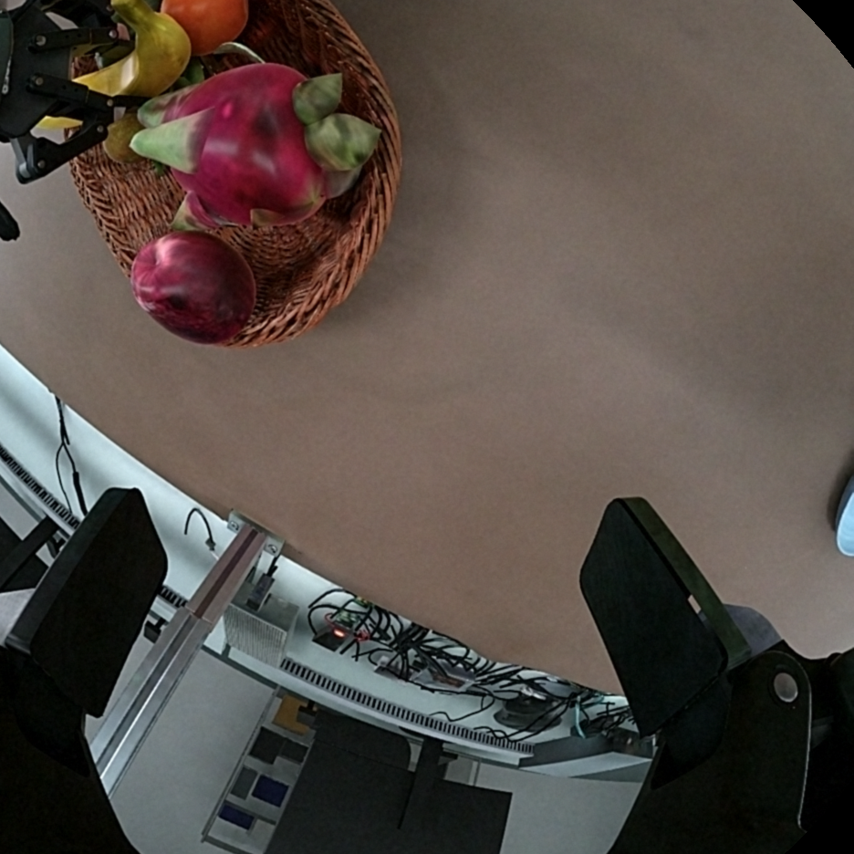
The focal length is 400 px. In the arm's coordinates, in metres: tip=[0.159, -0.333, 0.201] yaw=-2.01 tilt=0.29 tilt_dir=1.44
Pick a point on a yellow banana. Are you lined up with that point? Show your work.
Yellow banana: pixel (157, 64)
Spot straight below the gripper: (472, 271)
Error right in the image ~ -0.173 m
Error up in the image ~ 0.154 m
Image right, in the arm's axes = (cos(yaw), sin(yaw)) = (cos(-2.01), sin(-2.01)) = (-0.425, -0.905)
Image up, in the arm's axes = (-sin(yaw), cos(yaw)) = (0.905, -0.425)
Move = error right * image right + error up * image up = -0.173 * (-0.425, -0.905) + 0.154 * (0.905, -0.425) = (0.213, 0.091) m
New position = tip + move = (0.159, -0.333) + (0.213, 0.091) = (0.372, -0.242) m
Distance to move = sqrt(0.213**2 + 0.091**2) = 0.232 m
Lined up (within 0.02 m)? 0.232 >= 0.02, so no
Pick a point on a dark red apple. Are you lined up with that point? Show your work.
Dark red apple: pixel (215, 306)
Spot straight below the gripper: (472, 271)
Error right in the image ~ -0.141 m
Error up in the image ~ -0.006 m
Image right, in the arm's axes = (cos(yaw), sin(yaw)) = (cos(-2.01), sin(-2.01)) = (-0.425, -0.905)
Image up, in the arm's axes = (-sin(yaw), cos(yaw)) = (0.905, -0.425)
Move = error right * image right + error up * image up = -0.141 * (-0.425, -0.905) + (-0.006) * (0.905, -0.425) = (0.054, 0.130) m
New position = tip + move = (0.159, -0.333) + (0.054, 0.130) = (0.213, -0.203) m
Distance to move = sqrt(0.054**2 + 0.130**2) = 0.141 m
Lined up (within 0.02 m)? 0.141 >= 0.02, so no
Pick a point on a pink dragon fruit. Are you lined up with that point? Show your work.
Pink dragon fruit: pixel (227, 163)
Spot straight below the gripper: (472, 271)
Error right in the image ~ -0.105 m
Error up in the image ~ 0.075 m
Image right, in the arm's axes = (cos(yaw), sin(yaw)) = (cos(-2.01), sin(-2.01)) = (-0.425, -0.905)
Image up, in the arm's axes = (-sin(yaw), cos(yaw)) = (0.905, -0.425)
Move = error right * image right + error up * image up = -0.105 * (-0.425, -0.905) + 0.075 * (0.905, -0.425) = (0.113, 0.063) m
New position = tip + move = (0.159, -0.333) + (0.113, 0.063) = (0.272, -0.270) m
Distance to move = sqrt(0.113**2 + 0.063**2) = 0.129 m
Lined up (within 0.02 m)? 0.129 >= 0.02, so no
